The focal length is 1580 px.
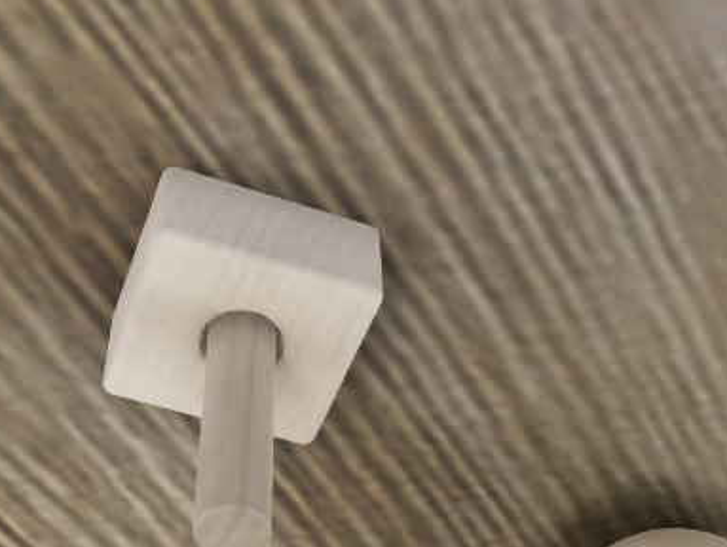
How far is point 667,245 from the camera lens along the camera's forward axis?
21.9 centimetres

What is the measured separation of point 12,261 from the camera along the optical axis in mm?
218

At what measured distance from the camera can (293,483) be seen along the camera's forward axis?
245 millimetres

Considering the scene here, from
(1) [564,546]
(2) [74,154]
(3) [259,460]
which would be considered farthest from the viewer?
(1) [564,546]

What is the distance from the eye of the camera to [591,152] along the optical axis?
8.25 inches

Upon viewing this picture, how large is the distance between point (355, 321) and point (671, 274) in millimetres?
48

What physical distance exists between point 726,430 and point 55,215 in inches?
4.14

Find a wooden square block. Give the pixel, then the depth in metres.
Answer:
(325, 323), 0.206 metres

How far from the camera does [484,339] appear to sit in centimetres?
22.8

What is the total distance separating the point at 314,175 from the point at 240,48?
21 mm

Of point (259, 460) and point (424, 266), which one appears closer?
point (259, 460)

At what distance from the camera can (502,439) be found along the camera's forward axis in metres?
0.240

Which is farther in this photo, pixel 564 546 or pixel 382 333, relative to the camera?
pixel 564 546

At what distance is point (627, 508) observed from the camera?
0.250 metres

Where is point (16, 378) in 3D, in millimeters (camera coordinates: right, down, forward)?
(-50, 15, 230)

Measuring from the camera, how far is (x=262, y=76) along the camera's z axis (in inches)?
7.95

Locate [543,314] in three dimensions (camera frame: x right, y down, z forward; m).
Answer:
(0.026, 0.006, 0.226)

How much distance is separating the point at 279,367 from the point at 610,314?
5.0 cm

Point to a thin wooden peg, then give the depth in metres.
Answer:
(230, 519), 0.179 metres
